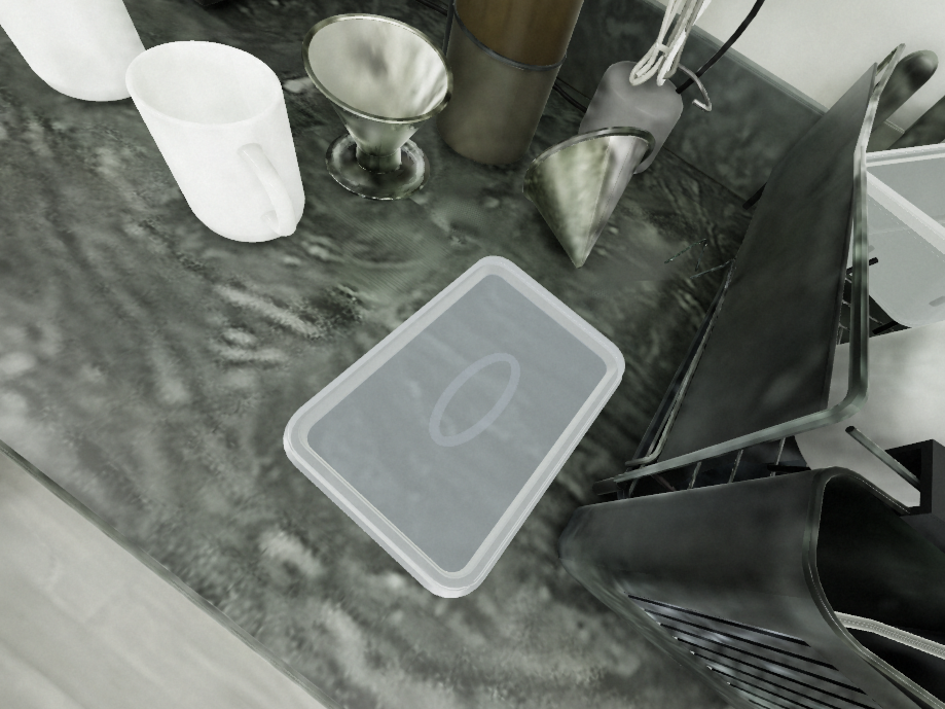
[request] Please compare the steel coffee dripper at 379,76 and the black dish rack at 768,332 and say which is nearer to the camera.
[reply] The black dish rack.
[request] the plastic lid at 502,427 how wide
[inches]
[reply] 5.8 inches.
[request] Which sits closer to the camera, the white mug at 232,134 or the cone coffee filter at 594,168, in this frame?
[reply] The white mug.
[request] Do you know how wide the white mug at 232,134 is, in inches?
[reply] 3.1 inches.
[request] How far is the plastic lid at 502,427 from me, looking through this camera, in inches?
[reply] 10.9 inches.
